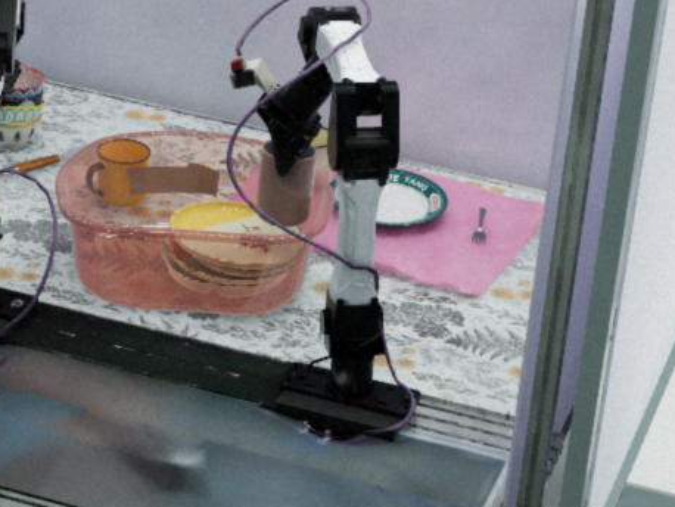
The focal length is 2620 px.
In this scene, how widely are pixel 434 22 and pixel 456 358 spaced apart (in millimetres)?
716

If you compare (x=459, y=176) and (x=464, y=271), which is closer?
(x=464, y=271)

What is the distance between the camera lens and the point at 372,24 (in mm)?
4463

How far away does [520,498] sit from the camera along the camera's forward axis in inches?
137.12

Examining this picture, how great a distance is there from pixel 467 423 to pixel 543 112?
80.3 cm

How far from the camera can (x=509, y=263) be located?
423.4 cm

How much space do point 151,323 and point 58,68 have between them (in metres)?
0.872

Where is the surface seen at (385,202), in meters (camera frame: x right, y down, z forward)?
(0.080, -0.085, 4.372)

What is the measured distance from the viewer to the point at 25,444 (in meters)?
3.676

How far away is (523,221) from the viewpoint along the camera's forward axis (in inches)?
171.08

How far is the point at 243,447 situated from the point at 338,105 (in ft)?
1.658

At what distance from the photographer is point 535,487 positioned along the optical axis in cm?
346.7

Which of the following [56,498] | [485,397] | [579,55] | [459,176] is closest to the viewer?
[579,55]

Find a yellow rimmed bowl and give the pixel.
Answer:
(21, 118)

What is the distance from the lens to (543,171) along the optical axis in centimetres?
448.6

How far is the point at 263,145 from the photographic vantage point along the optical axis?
400.3cm

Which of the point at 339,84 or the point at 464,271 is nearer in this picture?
the point at 339,84

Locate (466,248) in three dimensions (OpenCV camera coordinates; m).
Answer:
(0.210, -0.008, 4.260)
